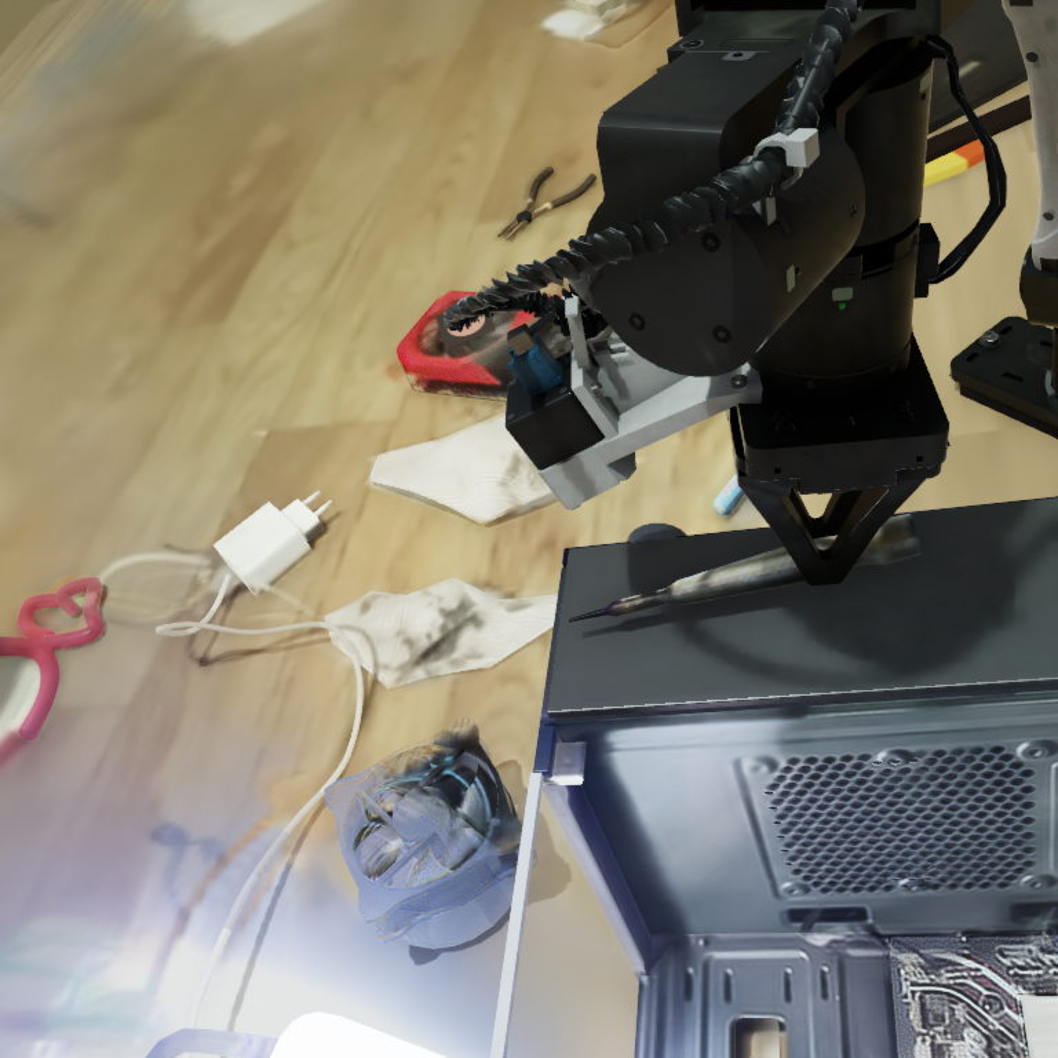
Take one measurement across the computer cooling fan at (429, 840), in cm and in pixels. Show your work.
True size ≈ 11.0 cm
Endpoints: (390, 755), (474, 938)
Apparent size = √((474 - 390)² + (938 - 755)²) = 201 px
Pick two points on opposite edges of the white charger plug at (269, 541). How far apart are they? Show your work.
True size ≈ 7.6 cm
Endpoints: (234, 572), (308, 509)
Apparent size = √((308 - 234)² + (572 - 509)²) = 97 px
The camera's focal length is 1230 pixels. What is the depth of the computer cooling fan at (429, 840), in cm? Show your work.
Depth = focal length · true size / apparent size = 1230 · 11.0 / 201 = 67.3 cm
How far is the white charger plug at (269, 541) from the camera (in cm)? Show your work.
Depth = focal length · true size / apparent size = 1230 · 7.6 / 97 = 96.4 cm
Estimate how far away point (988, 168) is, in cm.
39.0
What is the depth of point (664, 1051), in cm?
58.0
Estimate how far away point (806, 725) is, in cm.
47.7
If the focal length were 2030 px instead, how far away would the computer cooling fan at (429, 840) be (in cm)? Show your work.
Depth = focal length · true size / apparent size = 2030 · 11.0 / 201 = 111.1 cm
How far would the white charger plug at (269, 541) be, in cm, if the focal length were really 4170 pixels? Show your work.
Depth = focal length · true size / apparent size = 4170 · 7.6 / 97 = 326.7 cm
